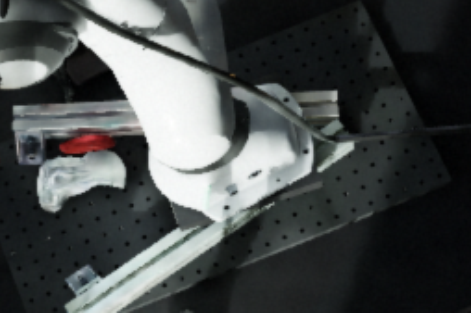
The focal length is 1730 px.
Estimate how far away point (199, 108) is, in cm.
199.0
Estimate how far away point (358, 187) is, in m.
2.390
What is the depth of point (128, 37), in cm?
184.9
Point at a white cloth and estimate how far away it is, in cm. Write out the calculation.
Location: (89, 169)
Edge pixels: (37, 190), (120, 160)
Size in pixels = sqrt((120 - 37)^2 + (190 - 160)^2) = 88 px
Actual size ≈ 12.5 cm
Depth = focal length * actual size / size in pixels = 1730 * 12.5 / 88 = 245.7 cm
